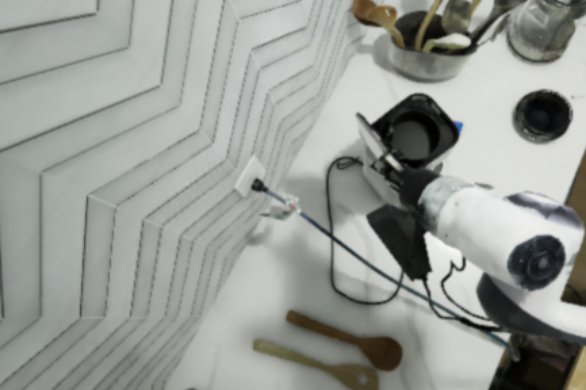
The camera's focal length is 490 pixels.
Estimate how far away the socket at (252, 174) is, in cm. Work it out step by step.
Physical size ≈ 7.5 cm
Endpoints: (241, 194), (259, 162)
Apparent size = √((259 − 241)² + (194 − 162)²) = 37 px
Distance = focal length × physical size ÷ apparent size = 490 × 7.5 ÷ 37 = 99.3 cm
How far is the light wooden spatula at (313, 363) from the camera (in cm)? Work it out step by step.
Physical size ≈ 29.7 cm
Endpoints: (253, 343), (378, 385)
Apparent size = √((378 − 253)² + (385 − 343)²) = 132 px
Distance = focal length × physical size ÷ apparent size = 490 × 29.7 ÷ 132 = 110.2 cm
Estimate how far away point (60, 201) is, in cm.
50.7
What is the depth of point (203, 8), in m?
0.59
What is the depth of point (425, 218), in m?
0.66
